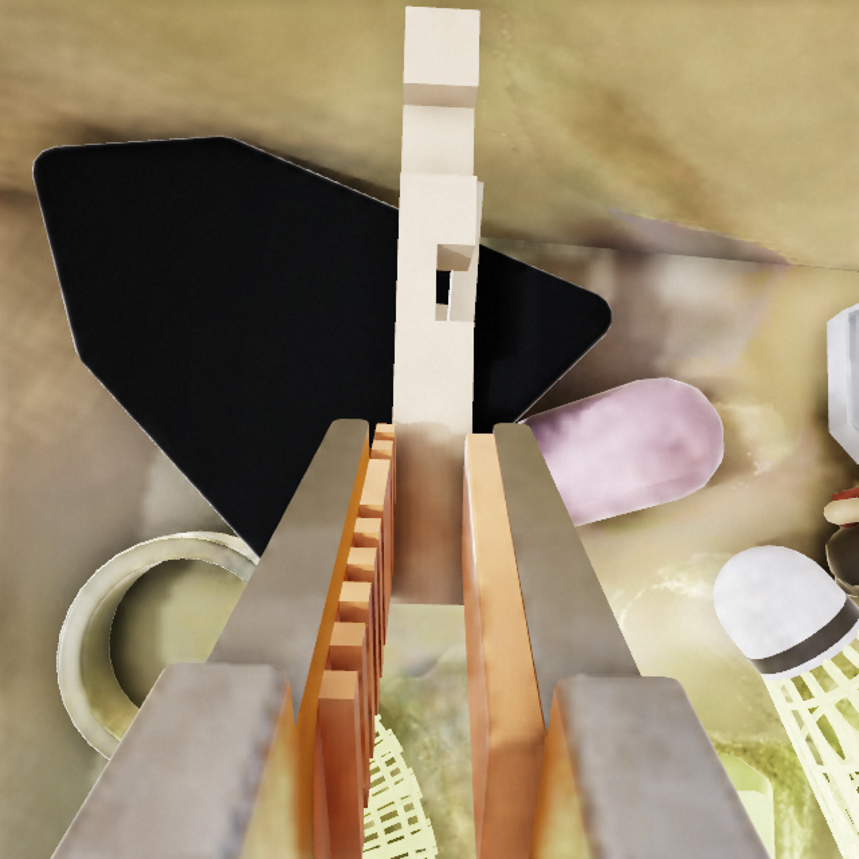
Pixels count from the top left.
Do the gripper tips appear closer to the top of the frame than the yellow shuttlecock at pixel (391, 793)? yes
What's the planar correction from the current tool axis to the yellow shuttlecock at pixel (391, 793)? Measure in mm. 9 to the left; 103 down
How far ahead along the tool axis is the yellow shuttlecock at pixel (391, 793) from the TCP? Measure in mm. 31
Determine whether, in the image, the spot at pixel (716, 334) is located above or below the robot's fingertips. above
